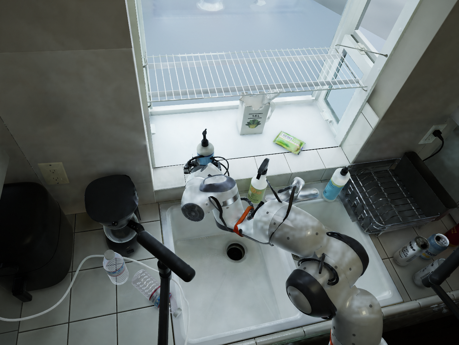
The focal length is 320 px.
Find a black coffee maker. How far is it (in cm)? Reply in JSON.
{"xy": [112, 202], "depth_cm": 102.1}
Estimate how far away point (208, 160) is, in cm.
121.9
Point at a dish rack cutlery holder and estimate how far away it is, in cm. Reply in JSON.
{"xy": [433, 191], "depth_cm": 130.3}
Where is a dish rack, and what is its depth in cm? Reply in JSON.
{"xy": [362, 168], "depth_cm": 143.9}
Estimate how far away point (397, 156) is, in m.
1.46
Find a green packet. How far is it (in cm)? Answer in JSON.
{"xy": [283, 142], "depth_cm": 145.6}
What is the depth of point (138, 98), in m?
0.89
